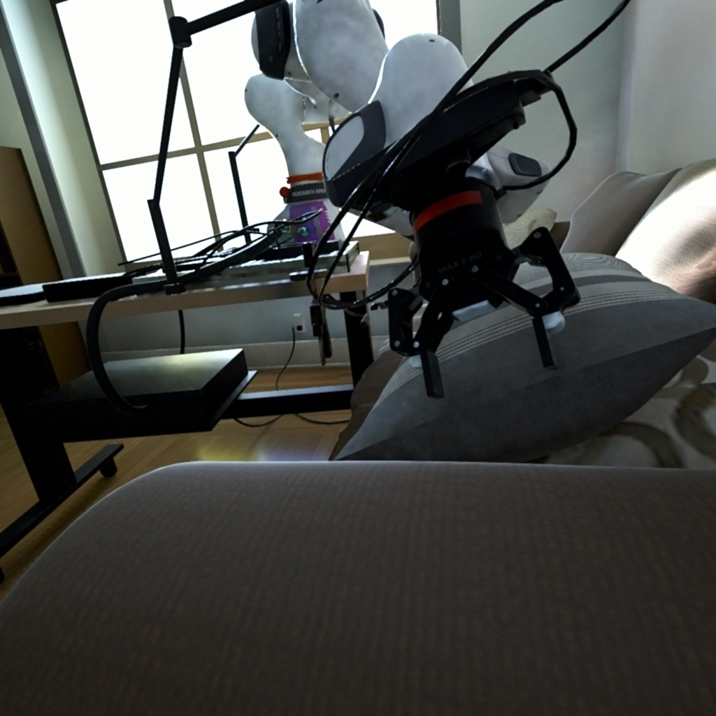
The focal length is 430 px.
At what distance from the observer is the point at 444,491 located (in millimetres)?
160

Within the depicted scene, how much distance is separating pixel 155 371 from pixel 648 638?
1330 millimetres

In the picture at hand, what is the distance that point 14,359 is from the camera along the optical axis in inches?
49.33

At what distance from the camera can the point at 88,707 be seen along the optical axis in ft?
0.39

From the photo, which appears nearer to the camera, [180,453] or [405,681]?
[405,681]

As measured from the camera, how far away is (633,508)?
5.65 inches

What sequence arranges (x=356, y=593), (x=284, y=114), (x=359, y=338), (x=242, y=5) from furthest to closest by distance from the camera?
(x=359, y=338), (x=284, y=114), (x=242, y=5), (x=356, y=593)

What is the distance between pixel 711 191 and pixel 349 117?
2.718 feet

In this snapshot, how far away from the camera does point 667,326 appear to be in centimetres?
31.1

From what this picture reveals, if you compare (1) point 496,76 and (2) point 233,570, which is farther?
(1) point 496,76

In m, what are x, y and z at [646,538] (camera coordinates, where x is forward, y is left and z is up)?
(0.132, -0.088, -0.055)

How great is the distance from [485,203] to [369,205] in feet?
0.38

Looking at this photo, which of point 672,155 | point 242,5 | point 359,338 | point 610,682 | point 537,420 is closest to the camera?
point 610,682

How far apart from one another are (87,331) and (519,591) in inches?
38.11

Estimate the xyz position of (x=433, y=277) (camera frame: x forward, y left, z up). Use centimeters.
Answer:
(36.8, -6.4, 6.9)

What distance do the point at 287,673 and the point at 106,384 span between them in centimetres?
95.3

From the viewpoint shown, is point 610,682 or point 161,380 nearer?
point 610,682

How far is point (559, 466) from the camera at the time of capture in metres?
0.18

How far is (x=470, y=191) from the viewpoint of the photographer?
0.34 metres

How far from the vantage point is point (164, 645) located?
0.421ft

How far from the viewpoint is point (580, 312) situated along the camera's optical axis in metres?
0.37

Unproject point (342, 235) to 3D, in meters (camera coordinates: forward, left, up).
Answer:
(1.076, 0.039, 0.306)
